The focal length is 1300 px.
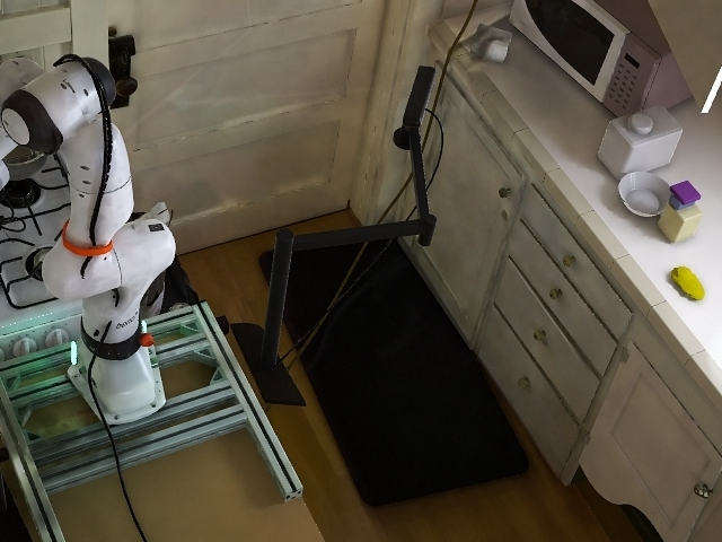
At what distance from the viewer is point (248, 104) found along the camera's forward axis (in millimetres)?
3703

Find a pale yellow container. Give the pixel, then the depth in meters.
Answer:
(683, 219), 3.084 meters

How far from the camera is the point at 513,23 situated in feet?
11.695

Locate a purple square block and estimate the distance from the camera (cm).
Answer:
(683,189), 308.9 cm

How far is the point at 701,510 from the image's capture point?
3.141 metres

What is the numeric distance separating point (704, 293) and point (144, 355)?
1.323 metres

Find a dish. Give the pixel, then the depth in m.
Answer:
(649,192), 3.243 m

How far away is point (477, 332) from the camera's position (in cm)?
391.7

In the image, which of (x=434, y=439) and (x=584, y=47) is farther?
(x=434, y=439)

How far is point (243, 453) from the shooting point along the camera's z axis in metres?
2.652

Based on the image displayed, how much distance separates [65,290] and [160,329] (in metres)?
0.430

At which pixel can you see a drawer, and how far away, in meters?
(583, 333), 3.355 meters

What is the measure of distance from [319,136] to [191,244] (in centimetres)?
53.4

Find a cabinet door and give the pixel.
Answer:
(640, 454)

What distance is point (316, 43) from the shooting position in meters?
3.637

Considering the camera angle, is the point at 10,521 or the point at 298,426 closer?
the point at 10,521

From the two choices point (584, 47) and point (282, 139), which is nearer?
point (584, 47)

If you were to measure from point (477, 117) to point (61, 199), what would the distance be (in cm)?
115.5

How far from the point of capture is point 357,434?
375.1cm

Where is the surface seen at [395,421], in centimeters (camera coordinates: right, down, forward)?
(10.1, 44.1, 379.6)

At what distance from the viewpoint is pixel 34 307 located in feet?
9.038

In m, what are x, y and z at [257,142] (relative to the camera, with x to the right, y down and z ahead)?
(-0.307, -0.381, 3.851)
